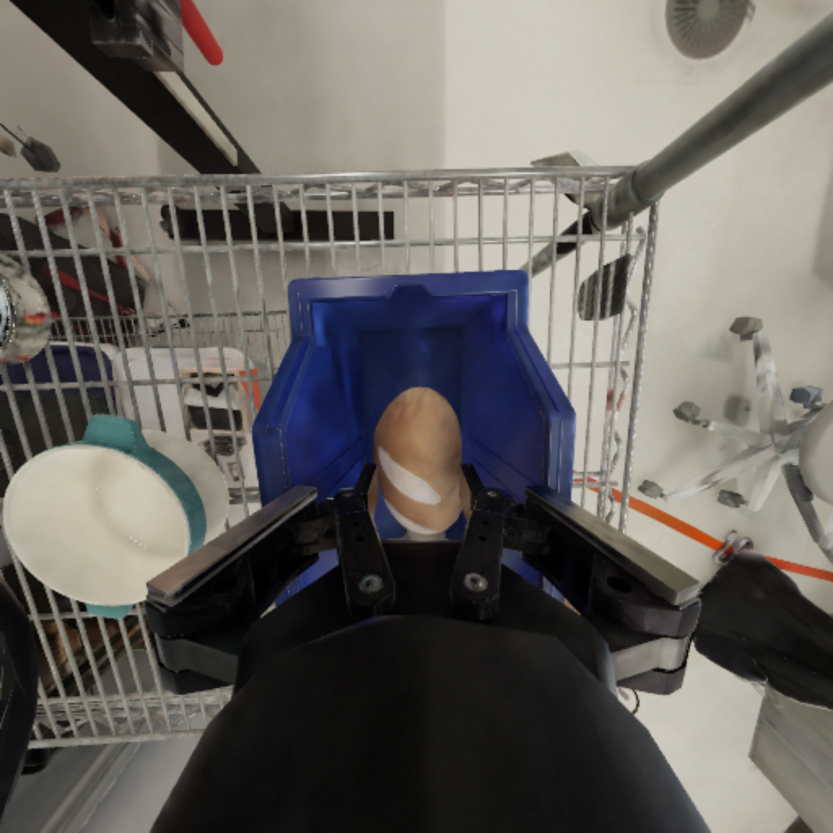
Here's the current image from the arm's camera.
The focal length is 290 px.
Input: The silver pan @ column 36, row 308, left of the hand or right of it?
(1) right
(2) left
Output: 2
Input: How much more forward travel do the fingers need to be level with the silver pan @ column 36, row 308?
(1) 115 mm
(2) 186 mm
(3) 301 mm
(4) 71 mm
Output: 4
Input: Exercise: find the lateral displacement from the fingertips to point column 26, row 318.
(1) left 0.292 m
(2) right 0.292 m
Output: 1
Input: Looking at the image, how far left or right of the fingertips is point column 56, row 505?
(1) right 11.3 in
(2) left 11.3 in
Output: 2
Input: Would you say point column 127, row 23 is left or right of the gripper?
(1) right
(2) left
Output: 2
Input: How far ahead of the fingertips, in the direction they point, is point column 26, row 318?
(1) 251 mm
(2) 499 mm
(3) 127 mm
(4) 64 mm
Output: 4
